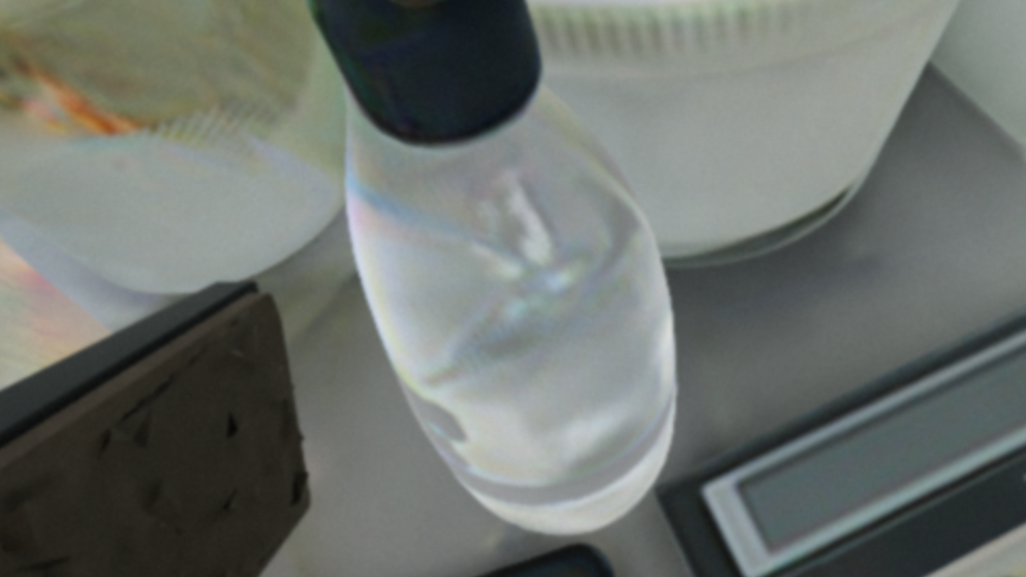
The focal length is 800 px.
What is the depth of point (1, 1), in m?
0.180
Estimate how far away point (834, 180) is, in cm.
25.5
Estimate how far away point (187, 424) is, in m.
0.064
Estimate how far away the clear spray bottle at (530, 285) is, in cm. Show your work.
Actual size ≈ 5.9 cm
Opposite edges: (376, 324), (658, 254)
Apparent size = sqrt((658 - 376)^2 + (324 - 254)^2) = 291 px
Depth = focal length * actual size / apparent size = 800 * 5.9 / 291 = 16.2 cm
